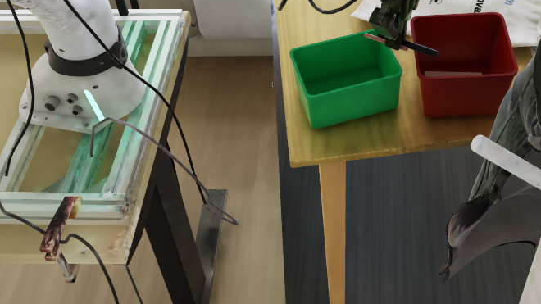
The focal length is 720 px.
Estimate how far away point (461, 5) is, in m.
1.191
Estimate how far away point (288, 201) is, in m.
1.571
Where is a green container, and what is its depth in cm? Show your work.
Location: (337, 83)
Edge pixels: (297, 90), (399, 64)
Size in pixels = sqrt((399 - 297)**2 + (90 - 64)**2) = 105 px
Actual size ~ 15.4 cm
Depth = focal length * actual size / size in pixels = 720 * 15.4 / 105 = 105.6 cm
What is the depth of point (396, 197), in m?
1.569
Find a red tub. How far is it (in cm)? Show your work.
Location: (479, 52)
Edge pixels: (462, 13), (467, 115)
Size in pixels = sqrt((467 - 462)**2 + (115 - 13)**2) = 102 px
Actual size ~ 14.9 cm
Depth = focal length * actual size / size in pixels = 720 * 14.9 / 102 = 105.2 cm
